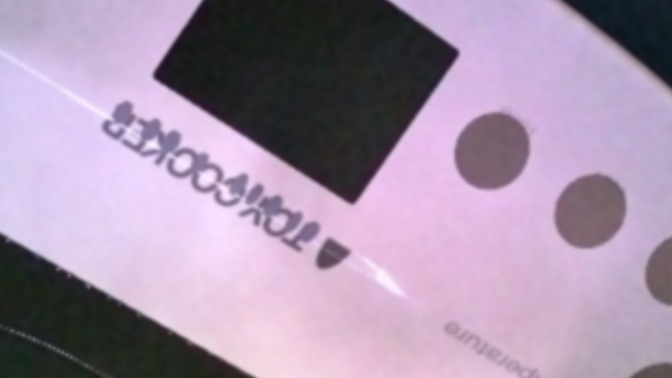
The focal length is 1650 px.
What's the camera depth reading for the point at column 655, row 372? (in cm) Reply in plain English.
The estimated depth of the point at column 655, row 372 from the camera is 20.0 centimetres.

Estimate the distance that separates the point at column 264, row 170 and the point at column 117, row 238. (in cm) Reply in plain English.
A straight line from the point at column 264, row 170 to the point at column 117, row 238 would be 1.8 centimetres long.

Work out how far the point at column 117, row 238 is from the camera's viewpoint. (in cm) Reply in plain English.
The point at column 117, row 238 appears at a camera distance of 18.3 centimetres.

